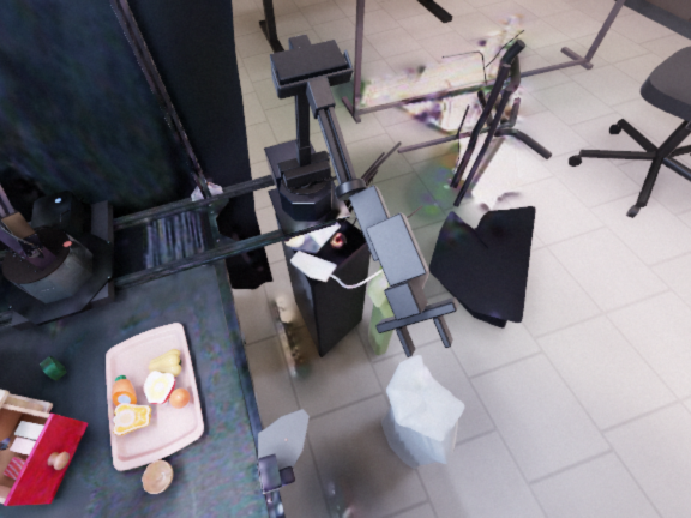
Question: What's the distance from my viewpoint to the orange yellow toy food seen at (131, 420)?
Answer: 54.6 cm

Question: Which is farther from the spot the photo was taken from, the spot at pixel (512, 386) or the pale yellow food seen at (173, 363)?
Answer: The spot at pixel (512, 386)

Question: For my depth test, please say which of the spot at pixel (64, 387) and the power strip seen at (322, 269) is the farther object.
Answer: The power strip seen at (322, 269)

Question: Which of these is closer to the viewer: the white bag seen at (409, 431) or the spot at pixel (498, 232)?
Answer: The white bag seen at (409, 431)

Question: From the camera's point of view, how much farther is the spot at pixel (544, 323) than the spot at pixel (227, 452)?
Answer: 96.3 cm

